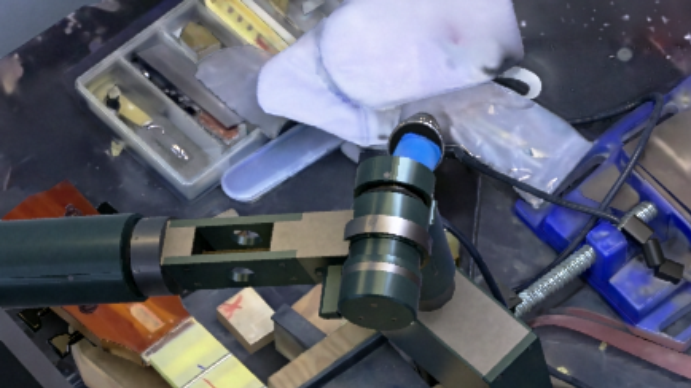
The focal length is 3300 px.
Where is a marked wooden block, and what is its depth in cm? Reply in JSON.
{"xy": [249, 314], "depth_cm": 219.9}
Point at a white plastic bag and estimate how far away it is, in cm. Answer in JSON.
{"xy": [343, 58], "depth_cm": 222.1}
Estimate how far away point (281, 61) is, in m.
2.24
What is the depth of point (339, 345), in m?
2.14
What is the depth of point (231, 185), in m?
2.27
